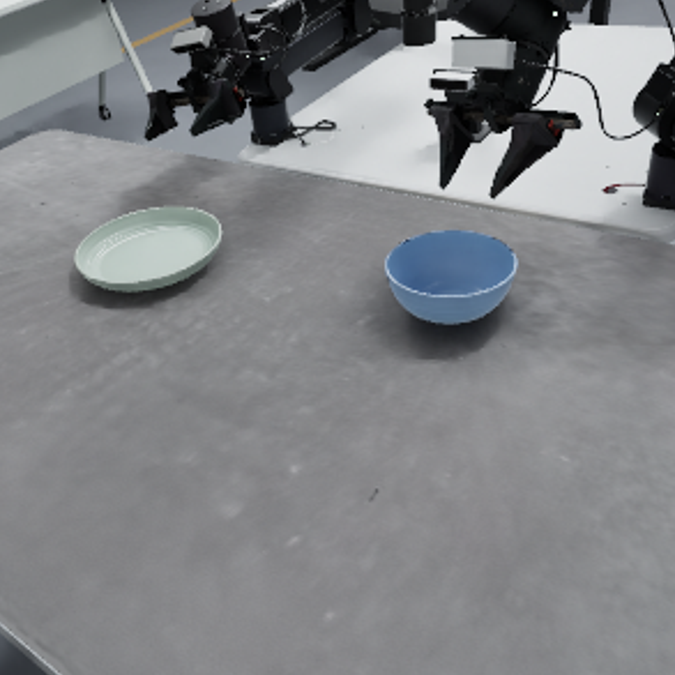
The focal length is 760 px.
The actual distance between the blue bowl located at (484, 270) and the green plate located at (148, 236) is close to 18.4 inches.
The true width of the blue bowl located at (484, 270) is 5.2 inches.
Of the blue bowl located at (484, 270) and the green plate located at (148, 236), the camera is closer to the blue bowl.
